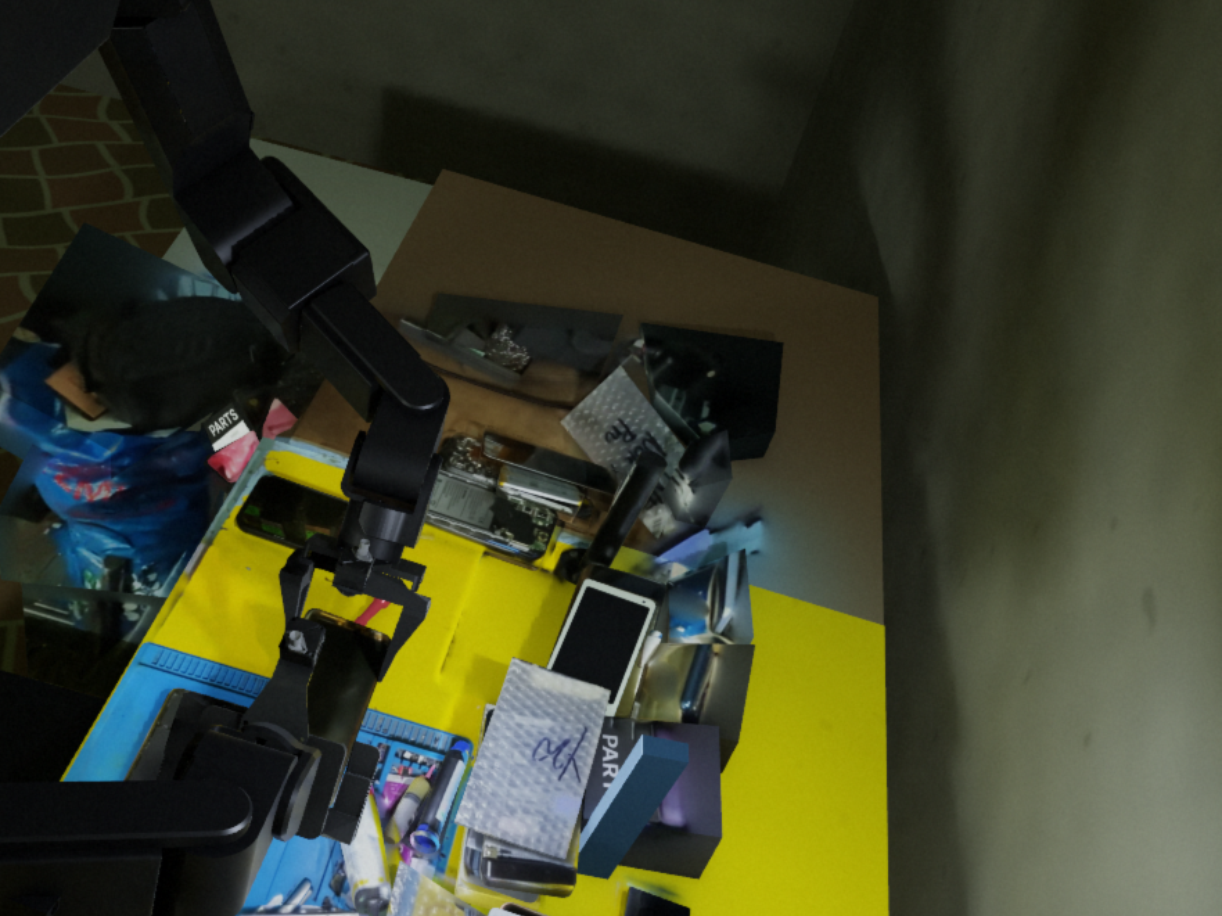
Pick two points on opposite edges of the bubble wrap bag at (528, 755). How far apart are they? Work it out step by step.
Actual span ≈ 9.3 cm
Opposite edges: (483, 740), (588, 775)
Span in pixels = √((588 - 483)² + (775 - 740)²) = 111 px
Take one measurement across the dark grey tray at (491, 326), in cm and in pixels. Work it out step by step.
Actual span ≈ 23.4 cm
Opposite edges: (426, 330), (609, 351)
Span in pixels = √((609 - 426)² + (351 - 330)²) = 184 px
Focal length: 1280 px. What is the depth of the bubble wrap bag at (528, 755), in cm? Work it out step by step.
Depth = focal length · actual span / span in pixels = 1280 · 9.3 / 111 = 107.2 cm
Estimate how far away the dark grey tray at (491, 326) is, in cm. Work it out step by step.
Depth = focal length · actual span / span in pixels = 1280 · 23.4 / 184 = 162.8 cm
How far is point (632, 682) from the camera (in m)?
1.172
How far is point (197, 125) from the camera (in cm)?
103.7
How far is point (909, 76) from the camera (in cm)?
215.1
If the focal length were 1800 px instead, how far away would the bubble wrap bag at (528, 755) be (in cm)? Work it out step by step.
Depth = focal length · actual span / span in pixels = 1800 · 9.3 / 111 = 150.8 cm
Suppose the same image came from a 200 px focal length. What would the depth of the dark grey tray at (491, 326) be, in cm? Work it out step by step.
Depth = focal length · actual span / span in pixels = 200 · 23.4 / 184 = 25.4 cm
